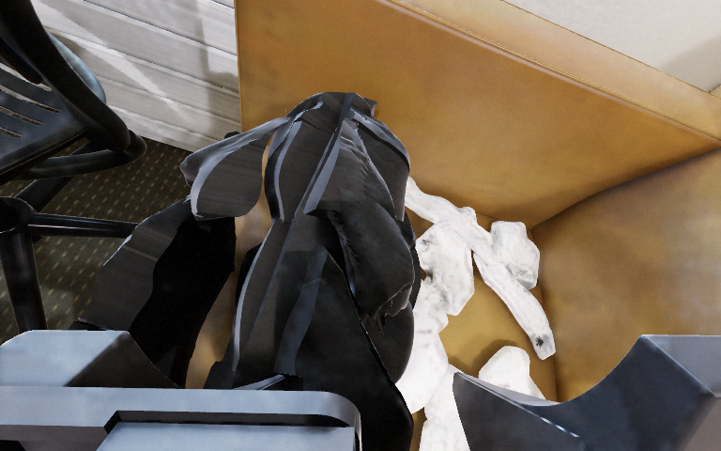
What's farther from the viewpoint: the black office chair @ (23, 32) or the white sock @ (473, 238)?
the white sock
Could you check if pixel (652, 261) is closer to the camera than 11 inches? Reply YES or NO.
NO
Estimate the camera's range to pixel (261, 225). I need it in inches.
15.7 inches
